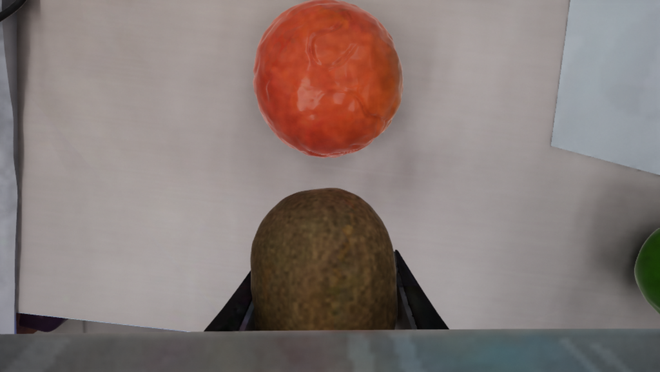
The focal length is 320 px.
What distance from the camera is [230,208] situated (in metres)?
0.22

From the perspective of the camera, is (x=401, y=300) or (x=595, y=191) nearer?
(x=401, y=300)

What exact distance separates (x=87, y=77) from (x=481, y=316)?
1.035ft

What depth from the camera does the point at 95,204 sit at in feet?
0.73

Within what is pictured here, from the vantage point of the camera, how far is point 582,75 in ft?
0.66

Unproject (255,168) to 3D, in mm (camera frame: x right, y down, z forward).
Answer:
(-50, -12, 216)

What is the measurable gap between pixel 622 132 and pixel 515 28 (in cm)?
9.8

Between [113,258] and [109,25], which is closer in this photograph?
[109,25]

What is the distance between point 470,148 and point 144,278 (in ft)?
0.81

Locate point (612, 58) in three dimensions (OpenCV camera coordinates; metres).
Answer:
(0.175, -0.079, 0.199)

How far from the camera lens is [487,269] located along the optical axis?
23.0 cm

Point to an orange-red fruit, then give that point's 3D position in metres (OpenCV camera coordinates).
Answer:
(320,79), at (-0.004, -0.044, 0.131)

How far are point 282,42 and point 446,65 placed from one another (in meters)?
0.12

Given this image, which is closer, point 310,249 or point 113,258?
point 310,249

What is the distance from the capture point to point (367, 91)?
13.7 cm

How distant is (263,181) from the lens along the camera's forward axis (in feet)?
0.71

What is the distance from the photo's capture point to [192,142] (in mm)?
213

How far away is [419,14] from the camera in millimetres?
196
